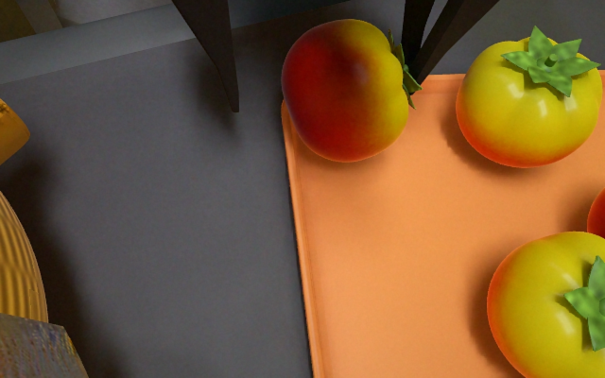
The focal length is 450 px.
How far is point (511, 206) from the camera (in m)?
0.26
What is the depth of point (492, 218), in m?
0.25
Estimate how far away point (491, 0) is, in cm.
18.2
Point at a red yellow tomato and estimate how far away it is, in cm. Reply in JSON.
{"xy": [361, 101], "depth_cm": 19.9}
